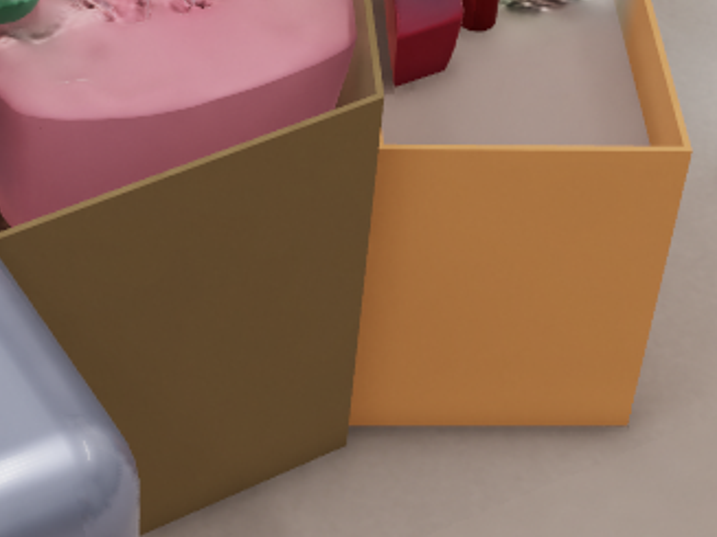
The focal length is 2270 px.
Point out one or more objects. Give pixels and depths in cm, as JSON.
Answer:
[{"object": "red pouch", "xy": [417, 3], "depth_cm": 160.4}]

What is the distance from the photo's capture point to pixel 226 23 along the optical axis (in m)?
1.538

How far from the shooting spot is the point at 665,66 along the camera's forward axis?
5.219ft

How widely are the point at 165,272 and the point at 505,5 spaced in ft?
1.364

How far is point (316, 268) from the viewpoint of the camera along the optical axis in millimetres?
1520

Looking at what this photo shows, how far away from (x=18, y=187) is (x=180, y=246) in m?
0.147

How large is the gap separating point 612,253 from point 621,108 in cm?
11.5

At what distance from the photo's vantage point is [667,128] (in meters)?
1.574

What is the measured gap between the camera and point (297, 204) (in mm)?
1466

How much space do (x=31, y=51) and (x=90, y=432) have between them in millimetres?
380

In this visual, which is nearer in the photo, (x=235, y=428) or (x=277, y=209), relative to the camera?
(x=277, y=209)

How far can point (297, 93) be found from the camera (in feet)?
5.057

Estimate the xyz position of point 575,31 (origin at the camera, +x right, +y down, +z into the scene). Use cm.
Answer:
(16.0, -17.5, 169.7)

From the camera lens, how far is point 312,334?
1563 mm

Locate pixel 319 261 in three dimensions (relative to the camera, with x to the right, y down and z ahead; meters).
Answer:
(-0.026, -0.004, 1.516)

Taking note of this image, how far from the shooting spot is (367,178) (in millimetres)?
1491
